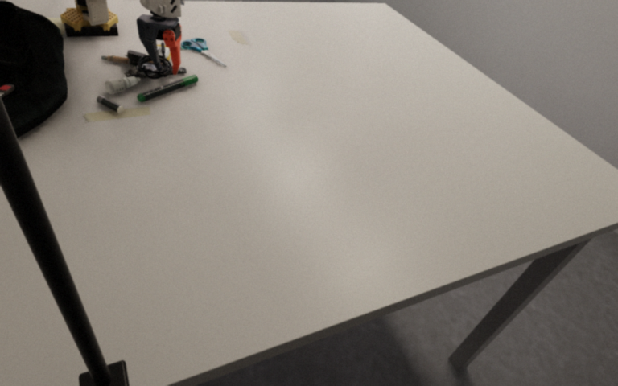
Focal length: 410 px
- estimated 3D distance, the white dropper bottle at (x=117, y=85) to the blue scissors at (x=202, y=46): 250 mm
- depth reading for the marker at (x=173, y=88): 755 mm
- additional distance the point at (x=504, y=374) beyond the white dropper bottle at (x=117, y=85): 557 mm
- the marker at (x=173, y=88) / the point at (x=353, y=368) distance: 931 mm
